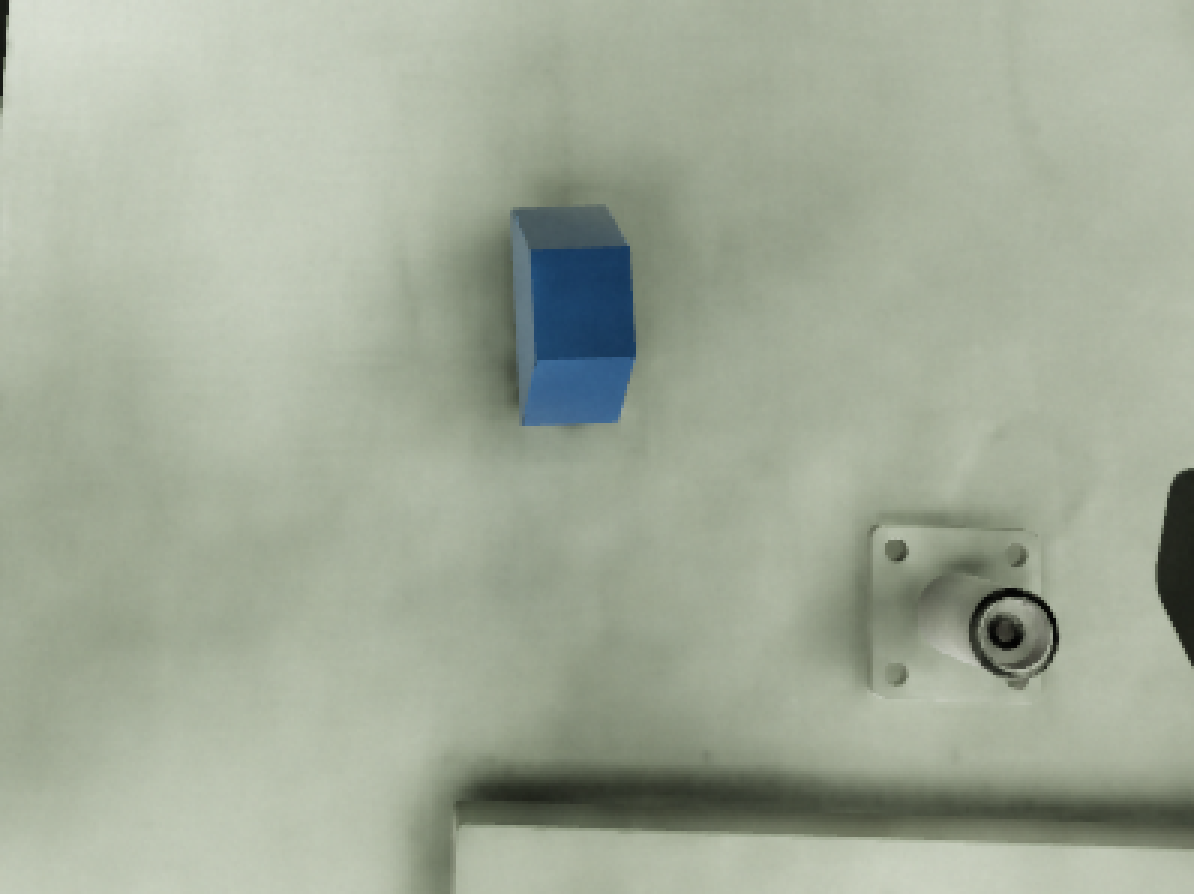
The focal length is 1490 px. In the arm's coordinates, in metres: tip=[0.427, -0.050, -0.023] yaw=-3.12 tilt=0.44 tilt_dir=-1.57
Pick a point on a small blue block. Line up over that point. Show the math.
Small blue block: at (553, 322)
Spot straight below the gripper: (522, 510)
Gap right in the image ≈ 0.000 m
Gap up in the image ≈ 0.018 m
Image right, in the arm's axes = (cos(yaw), sin(yaw)) = (cos(-3.12), sin(-3.12)) = (-1.000, -0.022)
Image up, in the arm's axes = (-sin(yaw), cos(yaw)) = (0.022, -1.000)
Move = gap right · image right + gap up · image up = 0.000 · (-1.000, -0.022) + 0.018 · (0.022, -1.000) = (0.000, -0.018) m
New position = tip + move = (0.427, -0.050) + (0.000, -0.018) = (0.427, -0.068) m
Distance to move = √(0.000² + (-0.018)²) = 0.018 m
Lined up before moving (within 0.02 m)? 0.018 < 0.02, so yes
